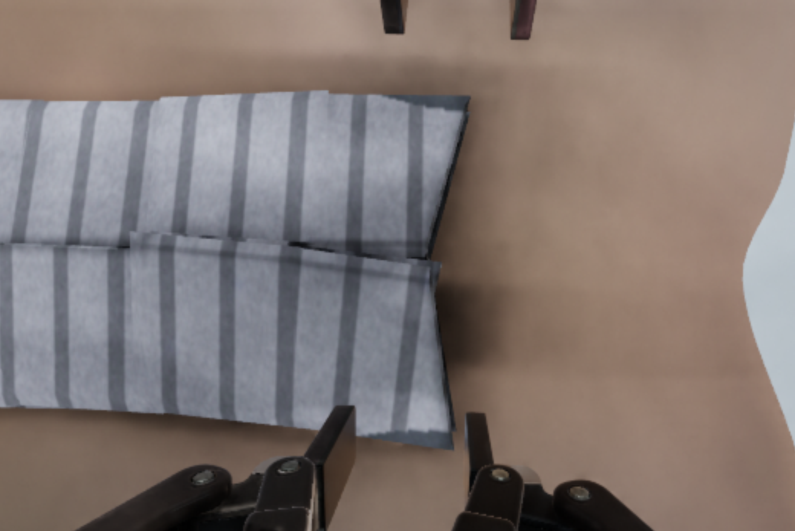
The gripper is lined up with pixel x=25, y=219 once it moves 18.5 cm to the left and 7.2 cm up.
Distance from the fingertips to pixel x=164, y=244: 13.3 cm.
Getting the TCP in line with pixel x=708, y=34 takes 14.4 cm to the right and 16.4 cm up.
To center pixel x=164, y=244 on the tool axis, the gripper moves 10.7 cm to the left and 6.2 cm up.
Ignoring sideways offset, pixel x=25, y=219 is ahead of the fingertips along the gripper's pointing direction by 6.9 cm.
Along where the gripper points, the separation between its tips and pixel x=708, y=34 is 11.4 cm.
